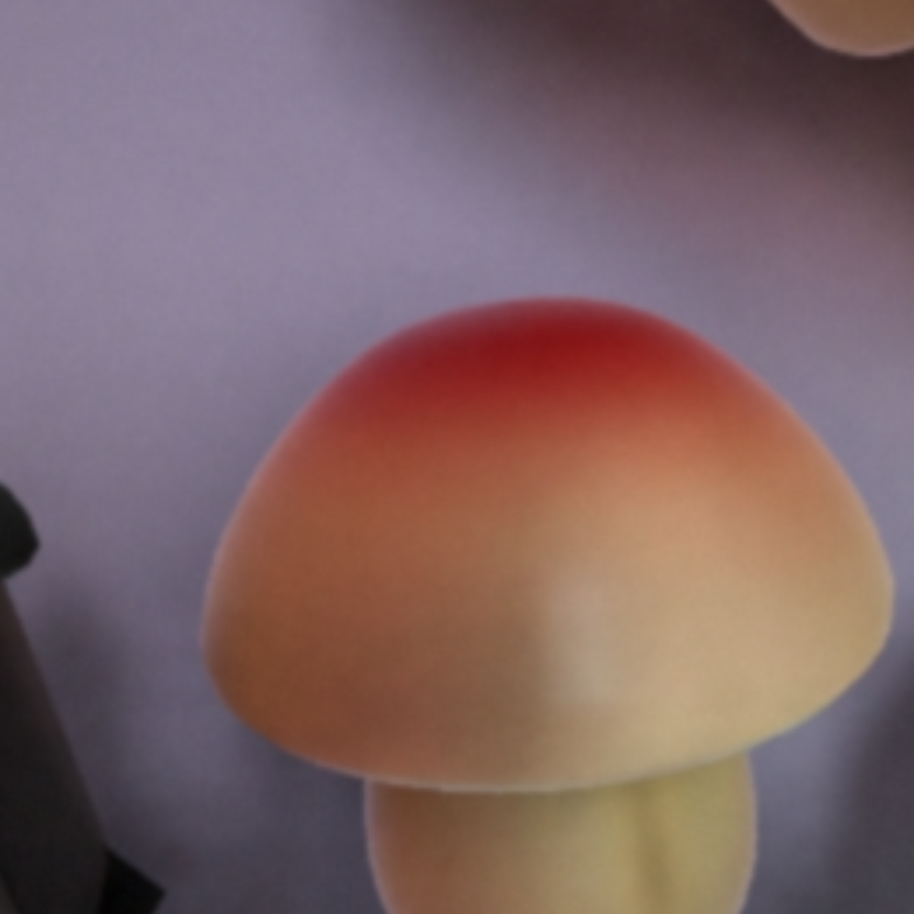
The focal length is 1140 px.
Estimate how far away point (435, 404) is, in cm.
9.4
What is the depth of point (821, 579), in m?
0.09
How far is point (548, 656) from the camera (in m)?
0.08
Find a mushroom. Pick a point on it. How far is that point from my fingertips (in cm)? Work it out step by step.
Where the fingertips would meet: pixel (527, 576), depth ≈ 13.1 cm
Mushroom: pixel (502, 565), depth ≈ 8.6 cm
Forward = object depth - fingertip depth = 8.6 - 13.1 = -4.5 cm
Right of the fingertips ≈ -0.4 cm
Down from the fingertips ≈ -0.3 cm
Distance = √(forward² + right² + down²) = √((-4.5)² + (-0.4)² + (-0.3)²) = 4.5 cm
